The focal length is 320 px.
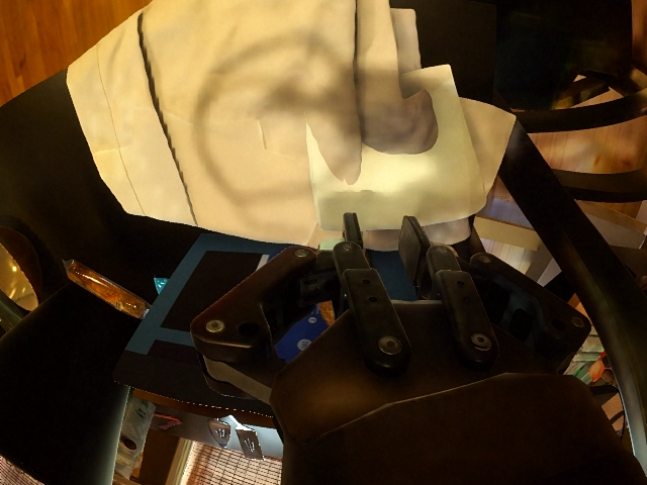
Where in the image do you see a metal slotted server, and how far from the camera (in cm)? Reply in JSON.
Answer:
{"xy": [212, 423], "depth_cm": 62.6}

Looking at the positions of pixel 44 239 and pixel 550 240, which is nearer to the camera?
pixel 550 240

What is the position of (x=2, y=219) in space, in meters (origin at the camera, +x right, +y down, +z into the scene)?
(-0.519, -0.037, 0.333)

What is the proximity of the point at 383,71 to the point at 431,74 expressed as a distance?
0.036 metres

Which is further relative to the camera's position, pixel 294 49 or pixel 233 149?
pixel 233 149

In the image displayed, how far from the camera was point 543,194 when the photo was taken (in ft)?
0.777

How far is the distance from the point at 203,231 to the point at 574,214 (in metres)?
0.340

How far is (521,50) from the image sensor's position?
15.48 inches

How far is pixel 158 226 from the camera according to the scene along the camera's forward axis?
0.993 feet

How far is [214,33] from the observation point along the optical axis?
17.2cm

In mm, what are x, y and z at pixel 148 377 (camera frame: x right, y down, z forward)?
(-108, 83, 165)

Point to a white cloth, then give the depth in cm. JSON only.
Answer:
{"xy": [205, 150], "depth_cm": 22.4}

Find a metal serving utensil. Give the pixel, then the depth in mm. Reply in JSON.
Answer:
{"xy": [244, 435], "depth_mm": 629}

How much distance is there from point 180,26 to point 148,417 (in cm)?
77.3

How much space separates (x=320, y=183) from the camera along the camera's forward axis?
0.223 m

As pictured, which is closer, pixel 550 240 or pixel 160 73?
pixel 160 73

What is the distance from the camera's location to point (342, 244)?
0.423ft

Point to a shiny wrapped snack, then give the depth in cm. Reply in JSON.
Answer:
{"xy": [109, 292], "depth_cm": 35.4}

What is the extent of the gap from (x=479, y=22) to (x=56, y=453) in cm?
53.8

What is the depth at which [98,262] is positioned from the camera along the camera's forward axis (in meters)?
0.350

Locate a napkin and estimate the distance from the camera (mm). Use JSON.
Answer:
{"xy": [402, 190], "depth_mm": 211}

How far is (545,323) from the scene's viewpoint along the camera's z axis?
3.38 inches
